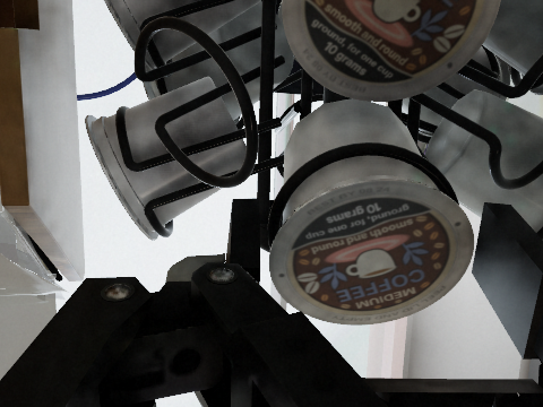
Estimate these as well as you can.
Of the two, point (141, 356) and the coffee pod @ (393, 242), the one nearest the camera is point (141, 356).
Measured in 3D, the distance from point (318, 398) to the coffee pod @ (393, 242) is 77 mm.
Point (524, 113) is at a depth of 223 mm.
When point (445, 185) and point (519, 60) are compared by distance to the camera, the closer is point (445, 185).
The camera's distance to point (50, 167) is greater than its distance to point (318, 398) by 162 mm.
